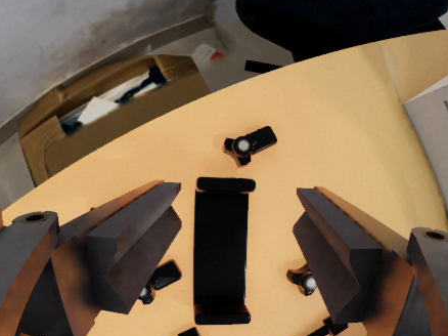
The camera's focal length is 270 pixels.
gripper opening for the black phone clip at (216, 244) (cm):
3.0
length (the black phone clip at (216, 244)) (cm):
7.5
